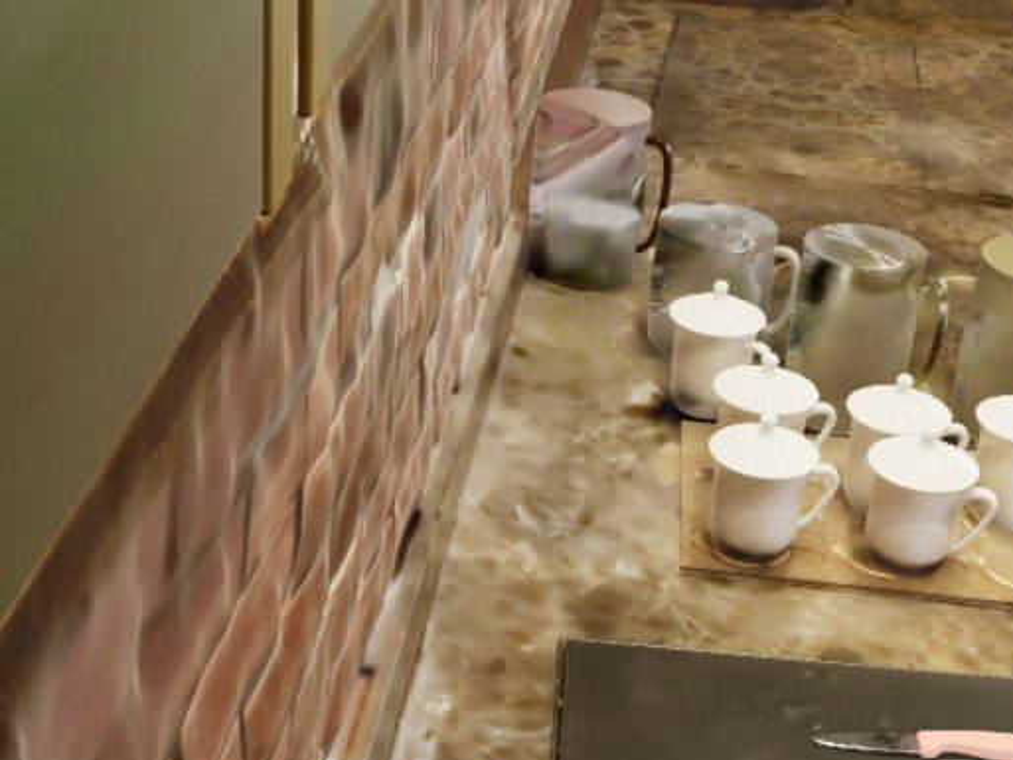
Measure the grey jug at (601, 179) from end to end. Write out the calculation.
True size ≈ 22.8 cm
Edges: (591, 293), (609, 91)
Size in pixels = √((609 − 591)² + (293 − 91)²) = 203 px
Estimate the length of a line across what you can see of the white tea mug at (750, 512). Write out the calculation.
True size ≈ 9.5 cm
Edges: (711, 511), (815, 515)
Size in pixels = √((815 − 711)² + (515 − 511)²) = 104 px
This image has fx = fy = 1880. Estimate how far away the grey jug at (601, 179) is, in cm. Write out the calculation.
Distance from the camera = focal length × true size / size in pixels = 1880 × 22.8 / 203 = 211.2 cm
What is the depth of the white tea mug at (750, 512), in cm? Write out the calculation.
Distance from the camera = focal length × true size / size in pixels = 1880 × 9.5 / 104 = 171.7 cm
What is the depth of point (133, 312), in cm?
67.7
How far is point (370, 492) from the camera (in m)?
1.31
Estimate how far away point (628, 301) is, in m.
2.13
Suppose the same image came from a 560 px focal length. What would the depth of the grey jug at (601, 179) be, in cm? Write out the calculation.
Distance from the camera = focal length × true size / size in pixels = 560 × 22.8 / 203 = 62.9 cm
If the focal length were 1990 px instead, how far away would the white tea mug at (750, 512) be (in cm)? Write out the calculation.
Distance from the camera = focal length × true size / size in pixels = 1990 × 9.5 / 104 = 181.8 cm
